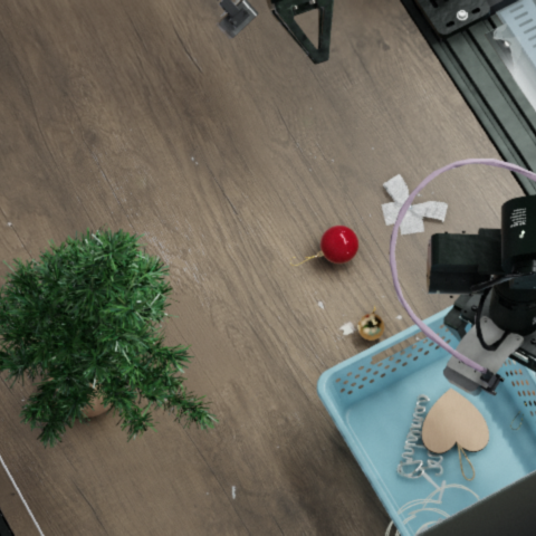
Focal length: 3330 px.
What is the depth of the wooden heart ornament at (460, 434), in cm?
374.0
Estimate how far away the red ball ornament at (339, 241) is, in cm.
375.7
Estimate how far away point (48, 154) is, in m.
3.899
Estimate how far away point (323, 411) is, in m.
3.749
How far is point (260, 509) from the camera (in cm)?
370.2
